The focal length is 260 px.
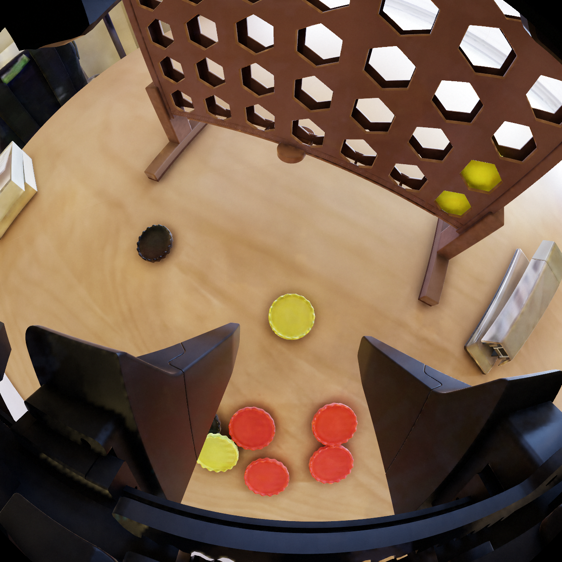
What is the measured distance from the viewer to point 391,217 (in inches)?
8.05

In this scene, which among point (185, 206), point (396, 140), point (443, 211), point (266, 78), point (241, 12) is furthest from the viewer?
point (266, 78)

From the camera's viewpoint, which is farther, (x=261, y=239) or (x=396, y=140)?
(x=261, y=239)

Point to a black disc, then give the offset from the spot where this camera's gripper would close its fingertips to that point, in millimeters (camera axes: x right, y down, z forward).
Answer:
(160, 239), offset (-106, -59, 85)

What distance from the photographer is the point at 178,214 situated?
0.20m

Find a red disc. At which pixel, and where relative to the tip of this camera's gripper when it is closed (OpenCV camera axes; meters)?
(257, 432), offset (-0.024, 0.078, 0.049)

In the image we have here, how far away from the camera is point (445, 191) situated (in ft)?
0.45

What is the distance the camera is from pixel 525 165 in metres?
0.08

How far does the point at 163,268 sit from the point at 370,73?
0.634 ft

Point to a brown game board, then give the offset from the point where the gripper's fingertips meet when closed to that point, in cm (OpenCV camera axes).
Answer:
(342, 74), offset (2.2, -12.6, -1.2)

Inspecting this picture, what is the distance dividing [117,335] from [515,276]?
369mm

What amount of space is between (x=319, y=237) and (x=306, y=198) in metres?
0.04

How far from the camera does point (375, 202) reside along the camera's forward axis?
0.682 ft

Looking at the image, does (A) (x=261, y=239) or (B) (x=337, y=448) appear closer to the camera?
(B) (x=337, y=448)

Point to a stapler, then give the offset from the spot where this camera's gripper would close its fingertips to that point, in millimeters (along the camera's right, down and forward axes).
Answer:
(490, 343), offset (159, 23, 48)

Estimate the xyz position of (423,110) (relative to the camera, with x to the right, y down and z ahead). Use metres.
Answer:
(0.068, -0.082, 0.092)

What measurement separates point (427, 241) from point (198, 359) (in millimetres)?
210

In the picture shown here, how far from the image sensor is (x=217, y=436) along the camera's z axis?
0.15 meters

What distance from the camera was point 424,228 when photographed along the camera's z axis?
0.665ft

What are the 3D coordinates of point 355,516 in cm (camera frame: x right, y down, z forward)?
(6.0, 18.9, 13.9)

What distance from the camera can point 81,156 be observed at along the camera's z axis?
0.747 feet

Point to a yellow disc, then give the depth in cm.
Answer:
(283, 313), 17.8 cm
